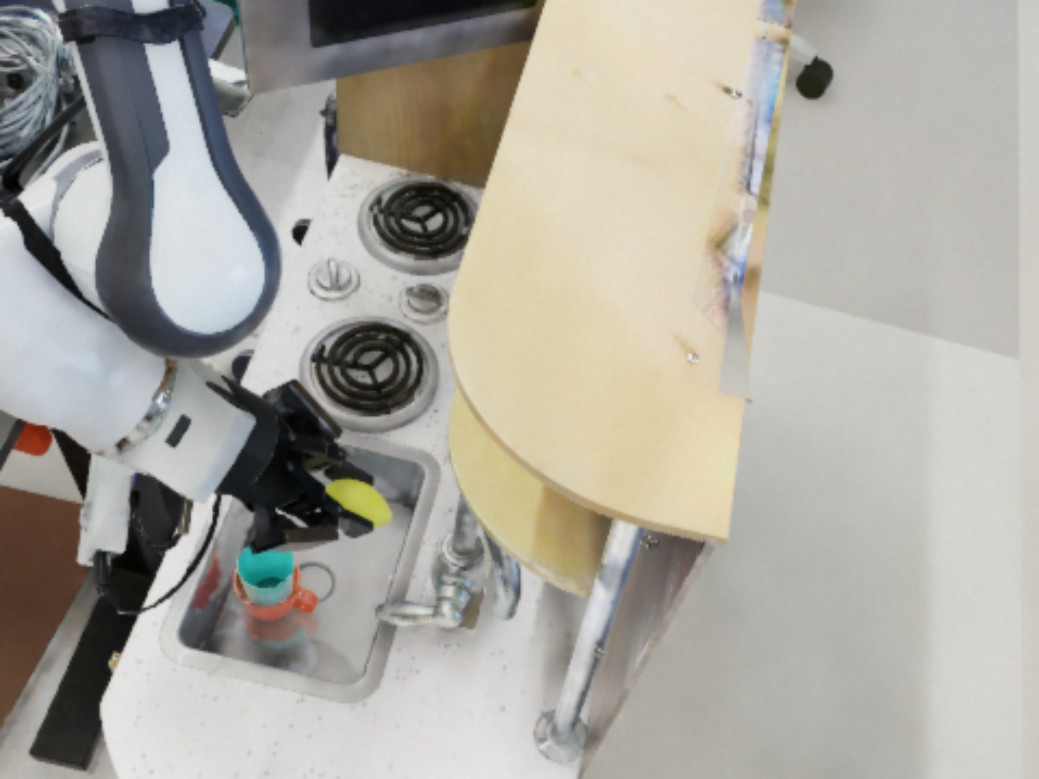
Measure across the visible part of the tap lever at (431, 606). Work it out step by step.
Real size ≈ 7.5 cm
Opposite edges: (377, 606), (463, 606)
Size in pixels = 463 - 377 = 86 px
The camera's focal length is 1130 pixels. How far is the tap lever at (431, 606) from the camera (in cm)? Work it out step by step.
Depth = focal length × real size / size in pixels = 1130 × 7.5 / 86 = 98.5 cm
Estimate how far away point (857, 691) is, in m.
1.614
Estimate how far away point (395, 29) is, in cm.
95.2
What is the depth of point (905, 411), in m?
1.894
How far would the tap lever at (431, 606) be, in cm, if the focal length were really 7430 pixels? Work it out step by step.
Depth = focal length × real size / size in pixels = 7430 × 7.5 / 86 = 648.0 cm
